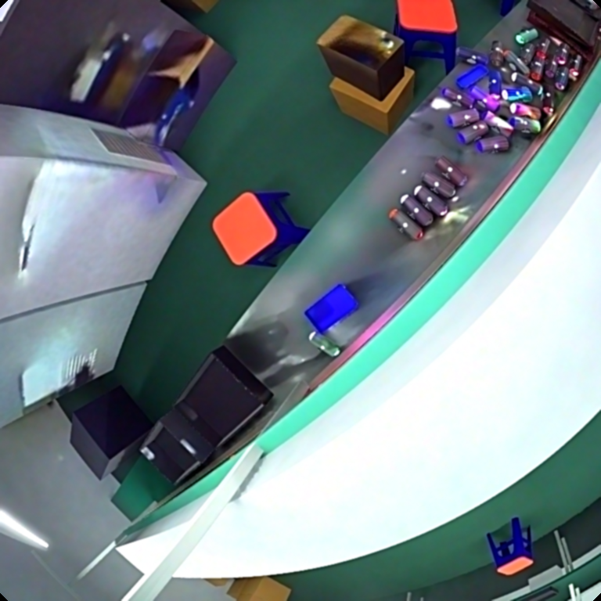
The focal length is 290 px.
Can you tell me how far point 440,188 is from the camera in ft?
2.449

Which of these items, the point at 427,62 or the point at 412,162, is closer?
the point at 412,162

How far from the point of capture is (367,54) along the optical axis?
817mm

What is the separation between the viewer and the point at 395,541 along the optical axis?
0.418 meters

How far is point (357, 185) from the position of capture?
86.2cm

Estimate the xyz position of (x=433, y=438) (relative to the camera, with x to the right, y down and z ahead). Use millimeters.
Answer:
(194, 201, 356)

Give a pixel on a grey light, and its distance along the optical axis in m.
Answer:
(524, 127), 0.604 m

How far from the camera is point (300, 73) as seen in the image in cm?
146.3

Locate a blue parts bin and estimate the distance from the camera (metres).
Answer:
(333, 306), 0.971 metres

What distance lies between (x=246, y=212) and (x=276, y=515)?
1.209 metres

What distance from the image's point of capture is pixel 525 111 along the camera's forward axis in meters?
0.581

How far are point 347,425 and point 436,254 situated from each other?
0.640m

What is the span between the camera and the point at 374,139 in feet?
4.736

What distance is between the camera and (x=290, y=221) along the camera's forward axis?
146.5 cm

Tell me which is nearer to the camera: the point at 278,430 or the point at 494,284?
the point at 494,284

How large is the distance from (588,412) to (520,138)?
0.842 metres

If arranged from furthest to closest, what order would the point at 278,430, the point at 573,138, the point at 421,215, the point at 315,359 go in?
the point at 315,359, the point at 421,215, the point at 278,430, the point at 573,138

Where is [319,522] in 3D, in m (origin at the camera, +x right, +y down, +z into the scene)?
(0.038, 0.443, 0.458)

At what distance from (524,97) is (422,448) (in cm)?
105.5
